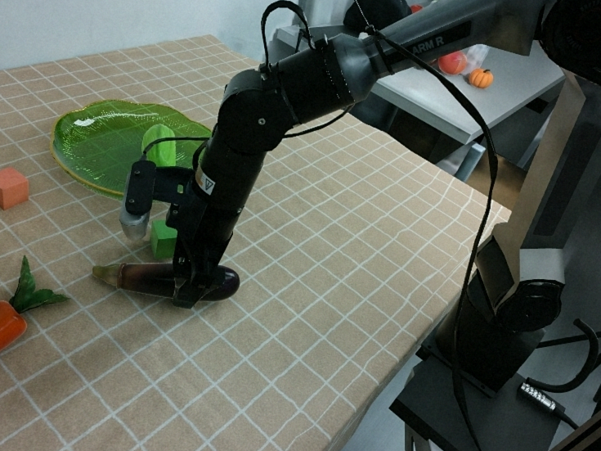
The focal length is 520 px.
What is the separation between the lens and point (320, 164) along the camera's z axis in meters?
0.905

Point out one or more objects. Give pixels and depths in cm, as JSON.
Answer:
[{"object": "red cube block", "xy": [10, 188], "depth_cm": 59.9}, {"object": "purple eggplant", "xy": [157, 279], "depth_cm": 56.3}]

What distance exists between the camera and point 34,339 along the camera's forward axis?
49.8 cm

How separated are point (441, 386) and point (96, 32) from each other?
0.881m

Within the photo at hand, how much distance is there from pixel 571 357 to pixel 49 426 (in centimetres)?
185.1

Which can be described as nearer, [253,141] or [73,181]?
[253,141]

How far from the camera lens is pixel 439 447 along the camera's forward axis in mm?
557

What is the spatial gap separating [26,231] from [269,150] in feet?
1.133

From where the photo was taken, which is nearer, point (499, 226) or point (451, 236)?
point (499, 226)

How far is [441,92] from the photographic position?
1.384 metres

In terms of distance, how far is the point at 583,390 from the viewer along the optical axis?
1759 millimetres

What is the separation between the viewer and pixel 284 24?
1.469 m

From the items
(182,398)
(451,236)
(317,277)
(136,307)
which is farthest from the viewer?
(451,236)

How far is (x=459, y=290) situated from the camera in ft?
2.482

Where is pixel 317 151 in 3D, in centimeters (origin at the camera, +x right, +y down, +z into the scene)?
(2.9, -13.2, 93.4)

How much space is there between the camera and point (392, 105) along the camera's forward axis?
5.432 ft

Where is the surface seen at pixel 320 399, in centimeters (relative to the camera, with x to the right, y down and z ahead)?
(2.0, 18.2, 54.8)

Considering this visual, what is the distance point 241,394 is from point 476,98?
3.781 ft
